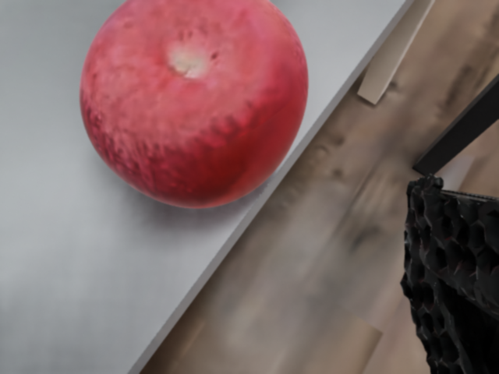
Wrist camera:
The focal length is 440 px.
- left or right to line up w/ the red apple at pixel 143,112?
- For the red apple at pixel 143,112, it's left.
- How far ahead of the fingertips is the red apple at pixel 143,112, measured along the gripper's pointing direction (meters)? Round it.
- 0.05 meters from the fingertips.
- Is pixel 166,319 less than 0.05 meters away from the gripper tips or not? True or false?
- False
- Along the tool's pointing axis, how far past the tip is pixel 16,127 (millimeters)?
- 107 millimeters from the fingertips.
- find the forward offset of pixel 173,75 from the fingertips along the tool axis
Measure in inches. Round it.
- Looks like 2 inches.
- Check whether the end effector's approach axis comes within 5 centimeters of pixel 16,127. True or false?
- False
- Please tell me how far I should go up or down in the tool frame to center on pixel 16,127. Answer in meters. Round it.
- Move the gripper 0.02 meters down.
